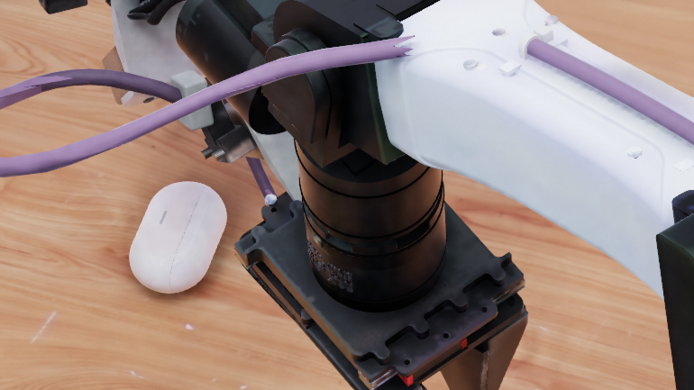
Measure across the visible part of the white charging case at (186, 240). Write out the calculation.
Real size ≈ 3.9 cm
Endpoints: (142, 221), (214, 252)
Size in the image = √((214 - 142)² + (252 - 221)²) = 78 px
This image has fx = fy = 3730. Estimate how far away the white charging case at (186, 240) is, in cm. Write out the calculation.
Distance from the camera = focal length · real size / size in the image = 3730 · 3.9 / 78 = 186.5 cm
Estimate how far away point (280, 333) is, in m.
1.823
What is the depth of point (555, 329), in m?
1.822
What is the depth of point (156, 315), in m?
1.832
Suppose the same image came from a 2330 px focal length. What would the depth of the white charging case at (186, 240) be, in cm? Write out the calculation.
Distance from the camera = focal length · real size / size in the image = 2330 · 3.9 / 78 = 116.5 cm
